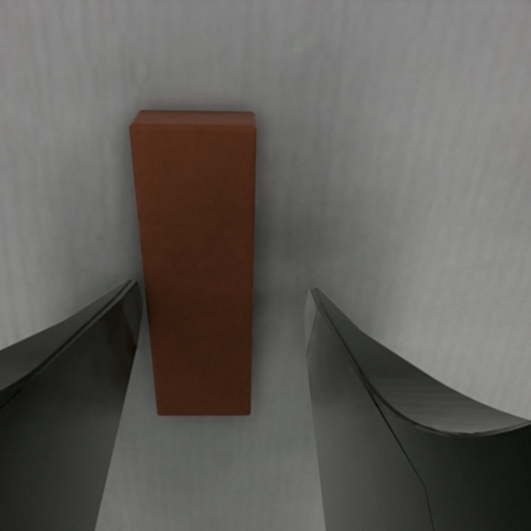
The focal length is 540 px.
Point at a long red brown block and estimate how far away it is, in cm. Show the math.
Position in the image: (201, 294)
Opposite edges: (142, 262), (254, 262)
Size in pixels = 254 - 142 = 112 px
True size ~ 2.9 cm
Depth = focal length * true size / size in pixels = 540 * 2.9 / 112 = 14.0 cm
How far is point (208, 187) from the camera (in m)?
0.130
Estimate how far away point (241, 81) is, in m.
0.132
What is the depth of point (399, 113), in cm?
13.7
